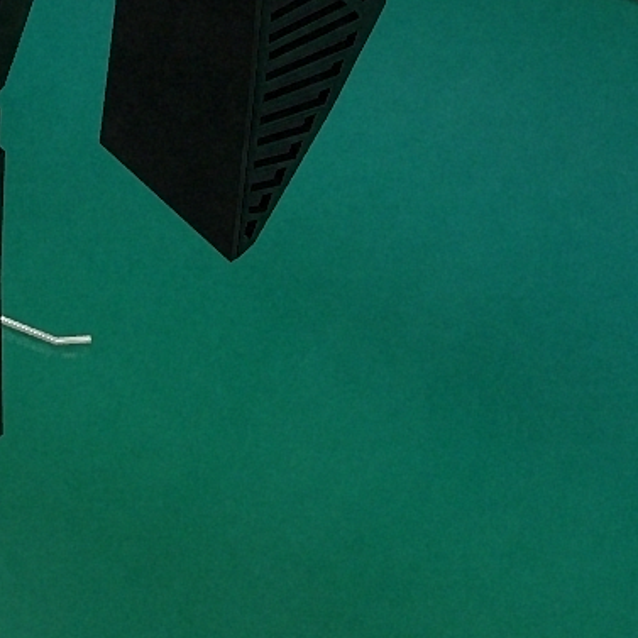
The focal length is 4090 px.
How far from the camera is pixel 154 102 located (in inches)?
21.89

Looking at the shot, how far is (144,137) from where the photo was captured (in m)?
0.564

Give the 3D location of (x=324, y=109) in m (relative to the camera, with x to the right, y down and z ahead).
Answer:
(0.001, -0.028, 0.555)

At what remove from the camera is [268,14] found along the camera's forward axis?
52.3cm

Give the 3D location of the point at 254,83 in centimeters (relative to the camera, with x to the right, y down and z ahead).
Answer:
(-0.8, -3.1, 53.4)

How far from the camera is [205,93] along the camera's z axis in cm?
54.4

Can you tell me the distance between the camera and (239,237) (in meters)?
0.563

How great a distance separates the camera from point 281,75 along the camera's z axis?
1.767 feet

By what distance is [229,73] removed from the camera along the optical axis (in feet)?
1.758

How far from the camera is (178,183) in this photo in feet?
1.852

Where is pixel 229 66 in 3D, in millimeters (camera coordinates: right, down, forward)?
(-12, -33, 535)

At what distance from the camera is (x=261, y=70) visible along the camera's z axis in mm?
533
